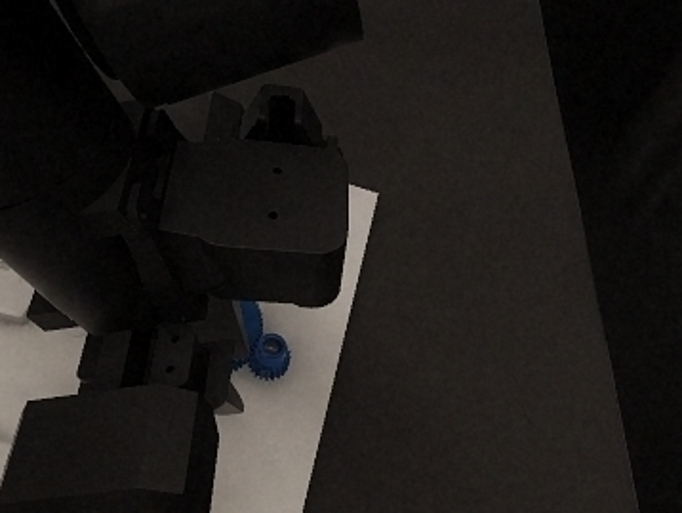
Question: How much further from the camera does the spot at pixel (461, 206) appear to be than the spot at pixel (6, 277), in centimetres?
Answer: 11.7

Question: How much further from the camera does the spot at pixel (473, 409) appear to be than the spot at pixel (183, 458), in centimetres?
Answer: 17.8

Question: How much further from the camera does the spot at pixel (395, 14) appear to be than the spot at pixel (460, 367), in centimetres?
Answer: 22.3

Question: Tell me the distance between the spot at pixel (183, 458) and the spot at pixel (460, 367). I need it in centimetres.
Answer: 23.1

